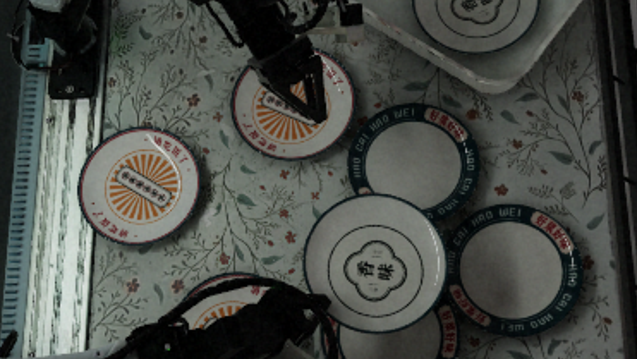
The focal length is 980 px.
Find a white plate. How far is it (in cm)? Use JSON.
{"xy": [378, 253], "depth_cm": 122.8}
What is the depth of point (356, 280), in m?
1.22
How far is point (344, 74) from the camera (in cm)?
139.8
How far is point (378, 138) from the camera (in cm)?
137.1
